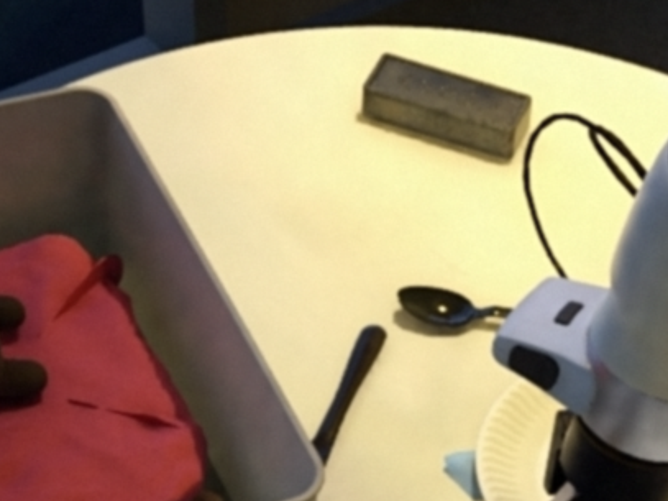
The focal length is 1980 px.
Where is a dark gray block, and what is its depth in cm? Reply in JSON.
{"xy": [484, 132], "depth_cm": 152.7}
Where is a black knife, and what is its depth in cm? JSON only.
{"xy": [353, 376], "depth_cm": 137.5}
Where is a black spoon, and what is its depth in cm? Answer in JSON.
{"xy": [440, 312], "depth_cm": 142.9}
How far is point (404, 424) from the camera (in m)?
1.36
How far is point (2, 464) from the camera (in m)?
1.19
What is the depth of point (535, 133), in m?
1.15
